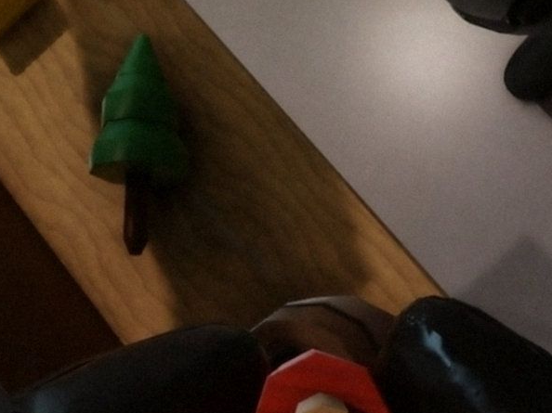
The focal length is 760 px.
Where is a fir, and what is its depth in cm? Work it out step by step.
Pixel: (139, 83)
Edge pixels: (99, 134), (188, 157)
Apparent size = sqrt((188 - 99)**2 + (157 - 134)**2) = 92 px
Real size ~ 2.7 cm
Distance from the camera = focal length * real size / apparent size = 760 * 2.7 / 92 = 22.3 cm
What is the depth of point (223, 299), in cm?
24.1
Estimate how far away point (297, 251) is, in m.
0.231
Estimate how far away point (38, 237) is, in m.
0.262
